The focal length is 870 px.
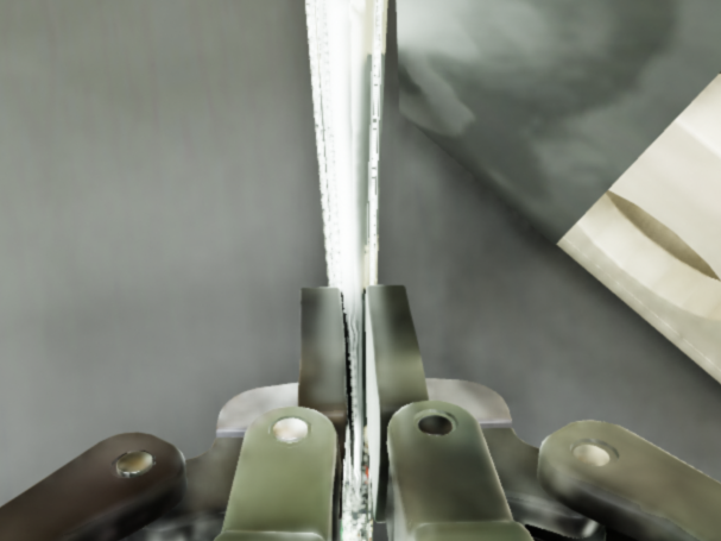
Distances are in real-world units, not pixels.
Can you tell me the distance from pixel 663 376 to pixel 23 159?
150 mm

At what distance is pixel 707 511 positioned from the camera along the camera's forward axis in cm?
10.0

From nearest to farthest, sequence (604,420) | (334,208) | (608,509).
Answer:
(608,509) < (334,208) < (604,420)

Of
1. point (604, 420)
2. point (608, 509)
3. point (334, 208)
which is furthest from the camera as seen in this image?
point (604, 420)

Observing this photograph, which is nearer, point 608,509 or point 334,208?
point 608,509

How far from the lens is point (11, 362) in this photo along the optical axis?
19.3 centimetres

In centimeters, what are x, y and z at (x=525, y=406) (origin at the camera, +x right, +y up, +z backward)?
(3.4, -2.8, -18.5)

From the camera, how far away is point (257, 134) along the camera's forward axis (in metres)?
0.197

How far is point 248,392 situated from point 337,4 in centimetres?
7.4

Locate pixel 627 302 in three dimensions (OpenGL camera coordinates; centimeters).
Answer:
(5.6, -0.7, -18.4)

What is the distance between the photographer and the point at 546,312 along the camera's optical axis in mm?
187

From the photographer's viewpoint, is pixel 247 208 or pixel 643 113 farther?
pixel 247 208

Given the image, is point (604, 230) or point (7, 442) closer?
point (604, 230)

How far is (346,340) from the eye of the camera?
0.504 ft

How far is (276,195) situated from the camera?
19.5 cm

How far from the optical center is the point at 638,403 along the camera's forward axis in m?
0.184

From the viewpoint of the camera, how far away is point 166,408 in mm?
189

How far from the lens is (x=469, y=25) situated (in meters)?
0.125

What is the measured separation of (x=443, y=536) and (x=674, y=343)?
0.110 m

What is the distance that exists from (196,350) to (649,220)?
99 millimetres

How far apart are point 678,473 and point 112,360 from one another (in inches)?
4.98

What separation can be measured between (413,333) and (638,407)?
0.070 metres

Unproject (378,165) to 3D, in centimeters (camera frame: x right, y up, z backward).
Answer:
(0.3, 1.9, -15.8)
